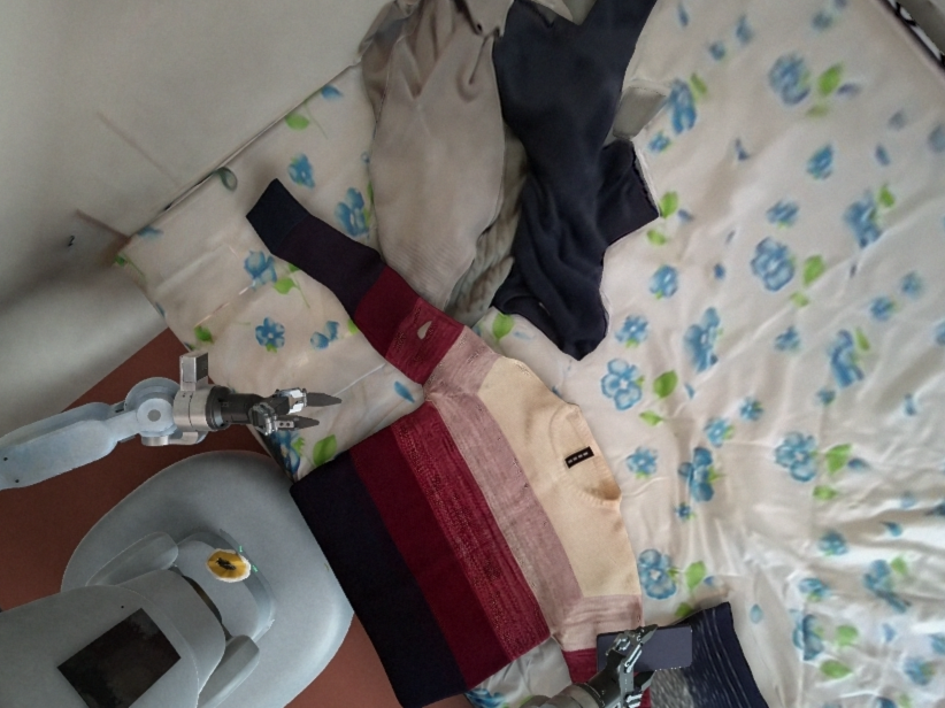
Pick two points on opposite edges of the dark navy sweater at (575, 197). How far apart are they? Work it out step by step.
Real span ~ 64.8 cm
Edge pixels: (568, 354), (585, 18)
Span in the image = sqrt((585 - 568)**2 + (354 - 18)**2) = 336 px
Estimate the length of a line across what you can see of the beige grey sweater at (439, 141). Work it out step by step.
Real span ~ 24.3 cm
Edge pixels: (374, 138), (504, 145)
Span in the image = sqrt((504 - 374)**2 + (145 - 138)**2) = 130 px
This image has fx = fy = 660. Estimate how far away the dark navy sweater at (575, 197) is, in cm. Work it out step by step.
Depth = focal length * real span / span in the image = 660 * 64.8 / 336 = 127.3 cm
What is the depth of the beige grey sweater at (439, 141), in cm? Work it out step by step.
Depth = focal length * real span / span in the image = 660 * 24.3 / 130 = 123.4 cm
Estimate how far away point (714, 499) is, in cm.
125.6
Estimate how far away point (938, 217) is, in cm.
132.0
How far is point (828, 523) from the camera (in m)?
1.27
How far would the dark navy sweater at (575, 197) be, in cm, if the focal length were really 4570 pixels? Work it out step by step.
Depth = focal length * real span / span in the image = 4570 * 64.8 / 336 = 881.4 cm
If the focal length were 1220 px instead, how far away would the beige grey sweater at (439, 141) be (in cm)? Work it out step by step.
Depth = focal length * real span / span in the image = 1220 * 24.3 / 130 = 228.0 cm
